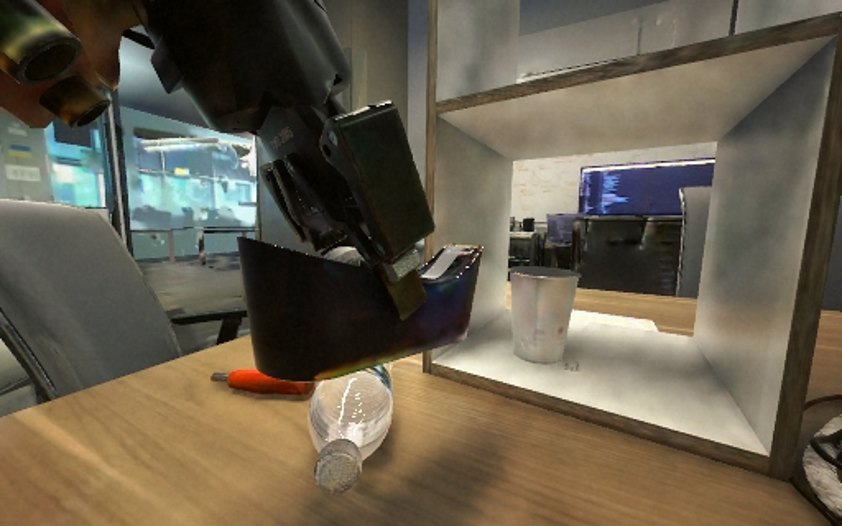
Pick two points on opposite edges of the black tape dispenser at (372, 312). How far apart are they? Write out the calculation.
Real span ≈ 14.3 cm
Edge pixels: (246, 308), (470, 316)
Span in the image = √((470 - 246)² + (316 - 308)²) = 224 px
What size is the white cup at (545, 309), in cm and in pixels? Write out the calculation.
Real span ≈ 13.1 cm
Edge pixels: (545, 266), (545, 364)
Span in the image = 364 - 266 = 98 px
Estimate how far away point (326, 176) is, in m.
0.149
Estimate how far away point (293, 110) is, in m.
0.135
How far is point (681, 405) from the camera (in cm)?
29.7
